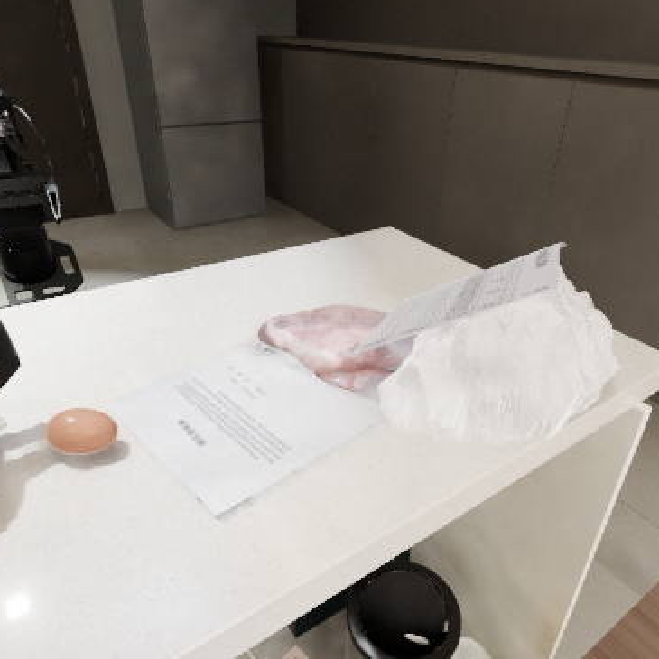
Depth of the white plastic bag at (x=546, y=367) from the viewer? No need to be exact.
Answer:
around 0.47 m
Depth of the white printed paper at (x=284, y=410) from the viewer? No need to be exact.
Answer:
around 0.55 m
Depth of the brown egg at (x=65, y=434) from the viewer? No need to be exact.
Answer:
around 0.47 m
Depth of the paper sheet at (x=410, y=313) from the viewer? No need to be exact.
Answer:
around 0.60 m
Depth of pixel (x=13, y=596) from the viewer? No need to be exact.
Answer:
around 0.37 m
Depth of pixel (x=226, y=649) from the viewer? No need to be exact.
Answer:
around 0.36 m
